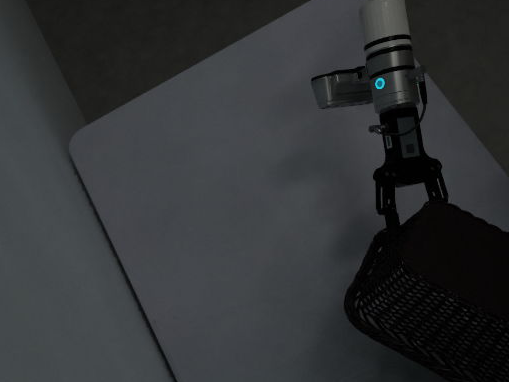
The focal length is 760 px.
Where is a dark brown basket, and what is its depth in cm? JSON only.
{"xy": [454, 245], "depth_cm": 91.3}
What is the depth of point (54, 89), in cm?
186.8
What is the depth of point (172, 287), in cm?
123.5
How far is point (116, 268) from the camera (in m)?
1.25
